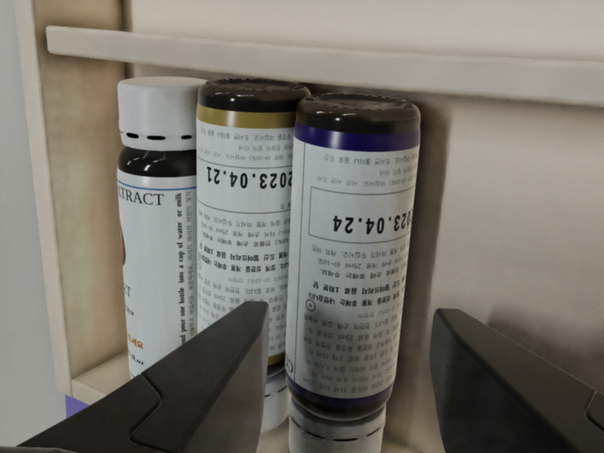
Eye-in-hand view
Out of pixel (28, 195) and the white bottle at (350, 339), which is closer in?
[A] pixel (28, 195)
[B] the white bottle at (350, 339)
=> B
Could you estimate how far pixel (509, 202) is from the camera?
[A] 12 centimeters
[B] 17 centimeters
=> A
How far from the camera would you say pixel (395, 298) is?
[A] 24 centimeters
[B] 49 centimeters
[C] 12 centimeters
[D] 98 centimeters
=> C
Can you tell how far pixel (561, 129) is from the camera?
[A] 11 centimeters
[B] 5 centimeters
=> A
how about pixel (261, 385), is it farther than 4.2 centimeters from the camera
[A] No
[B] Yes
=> B
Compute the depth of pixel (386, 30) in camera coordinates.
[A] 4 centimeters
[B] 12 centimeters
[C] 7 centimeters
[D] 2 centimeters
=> B
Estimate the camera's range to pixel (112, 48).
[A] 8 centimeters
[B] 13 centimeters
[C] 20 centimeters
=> B
